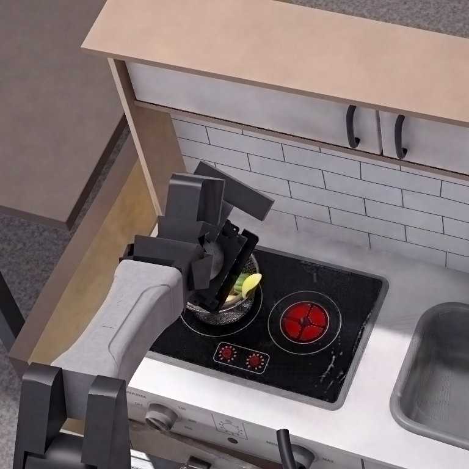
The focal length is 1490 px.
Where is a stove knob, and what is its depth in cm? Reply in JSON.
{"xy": [154, 418], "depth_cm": 185.9}
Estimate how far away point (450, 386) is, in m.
1.840
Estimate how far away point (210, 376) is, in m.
1.823
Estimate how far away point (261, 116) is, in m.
1.635
